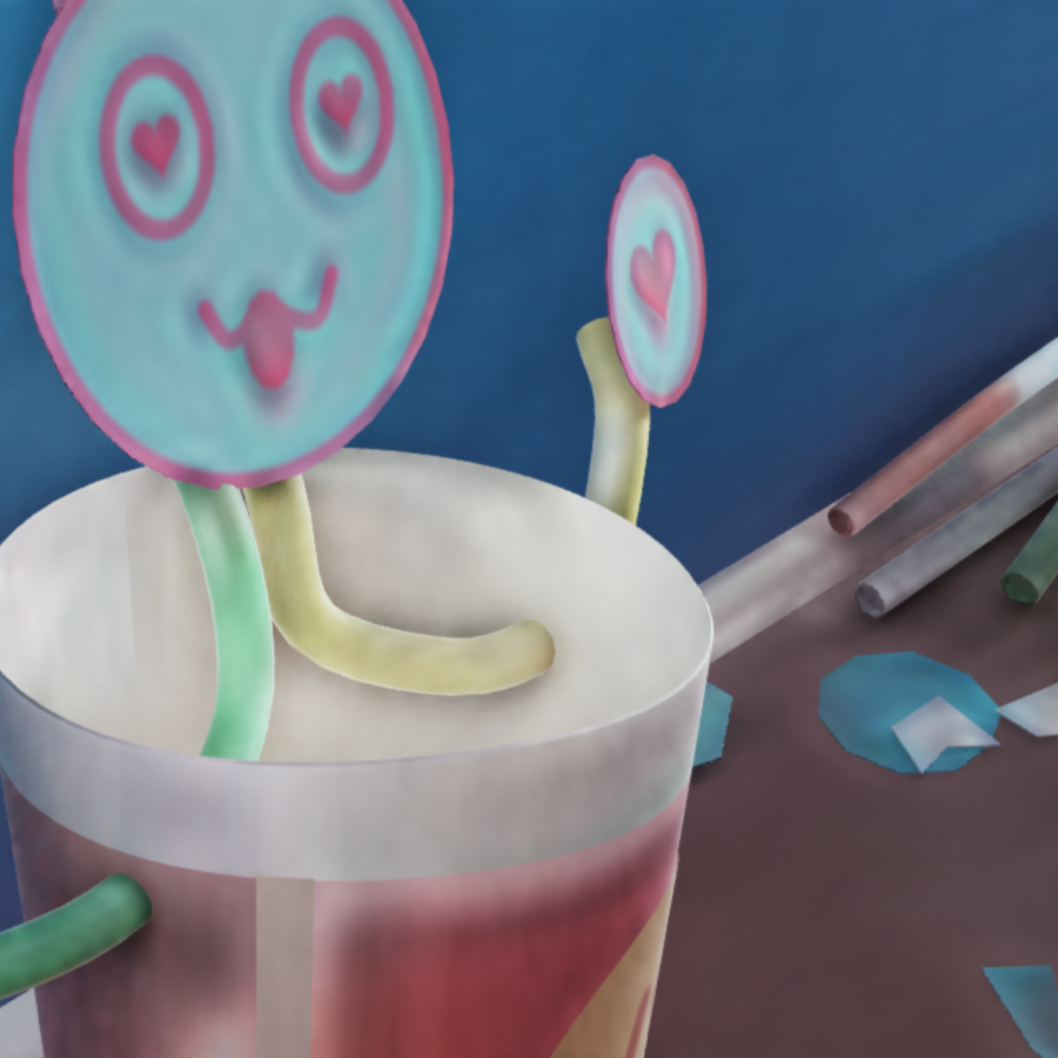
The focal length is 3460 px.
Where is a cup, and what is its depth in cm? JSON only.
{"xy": [318, 765], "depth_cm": 30.6}
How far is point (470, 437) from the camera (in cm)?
42.3
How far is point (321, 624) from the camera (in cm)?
35.0
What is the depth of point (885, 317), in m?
0.48
